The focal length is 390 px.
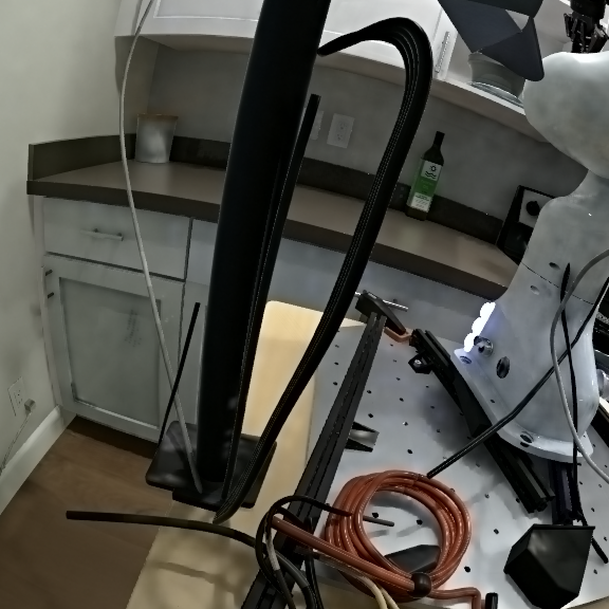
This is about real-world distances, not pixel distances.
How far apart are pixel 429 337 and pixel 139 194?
70.9 centimetres

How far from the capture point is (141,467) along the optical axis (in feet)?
3.899

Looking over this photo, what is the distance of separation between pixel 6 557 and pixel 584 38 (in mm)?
1941

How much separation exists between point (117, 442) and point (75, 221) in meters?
0.815

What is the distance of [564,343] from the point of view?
1.125 ft

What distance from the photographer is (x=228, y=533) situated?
0.194 metres

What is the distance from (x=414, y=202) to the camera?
1.290 metres

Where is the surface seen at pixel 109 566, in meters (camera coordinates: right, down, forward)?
(-0.564, 0.715, 0.831)

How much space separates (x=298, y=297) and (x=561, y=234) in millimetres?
631

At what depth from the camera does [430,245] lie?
959mm

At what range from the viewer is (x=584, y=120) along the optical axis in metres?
0.273

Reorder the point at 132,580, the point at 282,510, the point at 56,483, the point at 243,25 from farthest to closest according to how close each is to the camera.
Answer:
the point at 56,483 → the point at 243,25 → the point at 132,580 → the point at 282,510

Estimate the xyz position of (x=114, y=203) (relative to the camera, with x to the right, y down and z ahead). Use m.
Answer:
(-0.451, -0.258, 0.856)

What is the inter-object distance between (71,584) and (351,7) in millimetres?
1758

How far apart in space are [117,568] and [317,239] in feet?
3.380

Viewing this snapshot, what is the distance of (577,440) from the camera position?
0.246 meters

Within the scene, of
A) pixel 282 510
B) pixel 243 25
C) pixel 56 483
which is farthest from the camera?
pixel 56 483

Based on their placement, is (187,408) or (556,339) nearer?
(556,339)

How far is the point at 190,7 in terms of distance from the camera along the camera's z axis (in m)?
0.914

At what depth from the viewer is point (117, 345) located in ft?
3.443

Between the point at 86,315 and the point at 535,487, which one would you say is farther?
the point at 86,315

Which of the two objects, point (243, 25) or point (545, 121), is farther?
point (243, 25)

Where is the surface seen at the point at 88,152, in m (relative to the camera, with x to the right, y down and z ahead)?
(-0.675, -0.511, 1.066)
